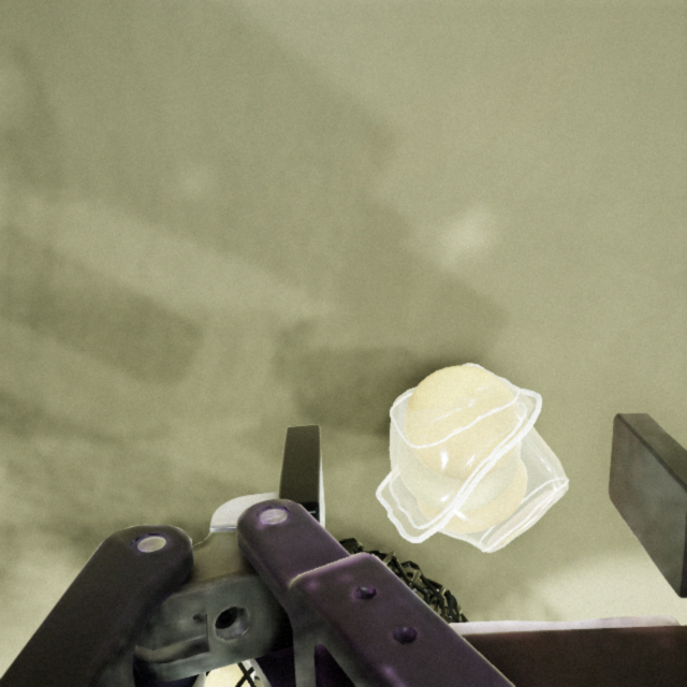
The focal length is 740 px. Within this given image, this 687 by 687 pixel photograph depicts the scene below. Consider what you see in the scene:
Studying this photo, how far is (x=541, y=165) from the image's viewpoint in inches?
5.95

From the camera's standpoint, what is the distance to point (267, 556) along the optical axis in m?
0.11

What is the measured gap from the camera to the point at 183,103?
14.2 centimetres

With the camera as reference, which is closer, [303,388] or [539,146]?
[539,146]

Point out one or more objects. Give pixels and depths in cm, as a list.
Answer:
- packaged food (467, 451): 15.1 cm

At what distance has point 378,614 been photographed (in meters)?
0.09

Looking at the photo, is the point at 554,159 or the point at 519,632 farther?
the point at 554,159

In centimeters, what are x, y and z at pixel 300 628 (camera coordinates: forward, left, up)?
(9.6, 0.6, -3.7)

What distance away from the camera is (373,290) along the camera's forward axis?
166 millimetres

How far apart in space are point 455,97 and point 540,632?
9.8 cm

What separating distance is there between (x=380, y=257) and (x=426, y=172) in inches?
0.84

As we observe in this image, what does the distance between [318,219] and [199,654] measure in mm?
87

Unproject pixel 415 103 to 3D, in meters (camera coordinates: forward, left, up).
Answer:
(0.143, -0.014, 0.047)

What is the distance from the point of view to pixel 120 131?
0.14 metres

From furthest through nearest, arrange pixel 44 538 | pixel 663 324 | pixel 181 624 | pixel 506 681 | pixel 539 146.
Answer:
pixel 44 538
pixel 663 324
pixel 539 146
pixel 181 624
pixel 506 681

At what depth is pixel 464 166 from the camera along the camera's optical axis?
0.15 metres

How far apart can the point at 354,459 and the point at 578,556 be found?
7.8 cm

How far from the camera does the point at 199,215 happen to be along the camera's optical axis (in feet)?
0.51
